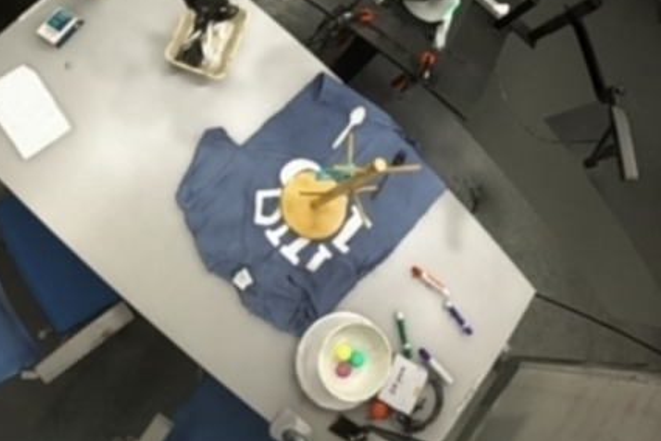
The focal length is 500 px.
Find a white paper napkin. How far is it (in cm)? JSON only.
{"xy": [27, 92], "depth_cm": 101.6}
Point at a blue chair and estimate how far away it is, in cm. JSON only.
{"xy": [235, 440], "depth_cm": 135.3}
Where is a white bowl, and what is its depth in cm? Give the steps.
Pixel: (377, 370)
Edges: (354, 321), (354, 400)
Size in the image = 400 - 321 = 79 px
Actual size ≈ 18.0 cm
Depth = focal length * actual size / size in the image = 500 * 18.0 / 79 = 113.9 cm
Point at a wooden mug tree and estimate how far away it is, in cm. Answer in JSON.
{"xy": [314, 210], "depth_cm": 115.1}
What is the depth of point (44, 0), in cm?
104.8
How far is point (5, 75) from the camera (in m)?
1.002
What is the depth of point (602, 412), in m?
1.382
